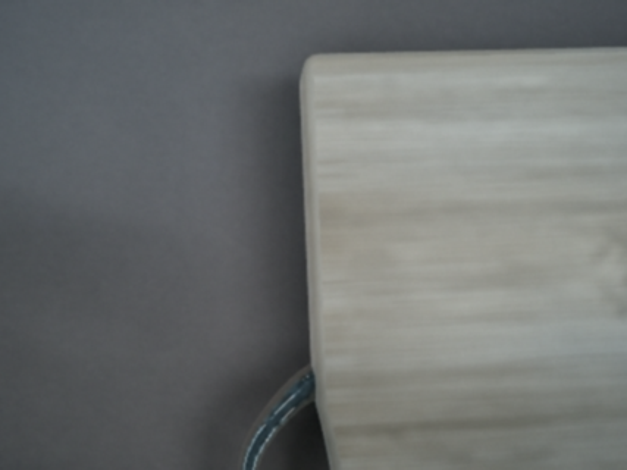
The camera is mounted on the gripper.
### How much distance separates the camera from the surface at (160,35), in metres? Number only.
0.159

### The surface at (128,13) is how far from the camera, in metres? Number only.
0.158

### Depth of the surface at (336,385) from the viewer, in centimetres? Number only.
13.5

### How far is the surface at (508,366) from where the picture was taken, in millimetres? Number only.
138

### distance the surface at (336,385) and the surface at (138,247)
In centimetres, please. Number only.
6.3

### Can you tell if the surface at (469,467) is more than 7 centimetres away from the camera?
Yes.

